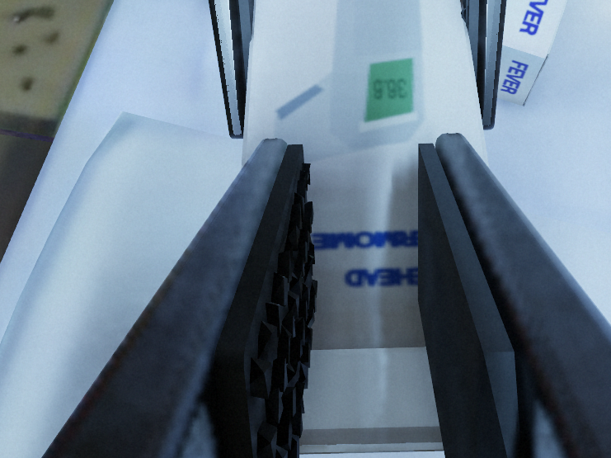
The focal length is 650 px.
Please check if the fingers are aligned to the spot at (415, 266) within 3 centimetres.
yes
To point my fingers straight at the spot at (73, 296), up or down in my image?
down
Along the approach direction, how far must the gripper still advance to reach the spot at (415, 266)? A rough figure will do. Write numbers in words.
one centimetre
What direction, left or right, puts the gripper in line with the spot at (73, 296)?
left
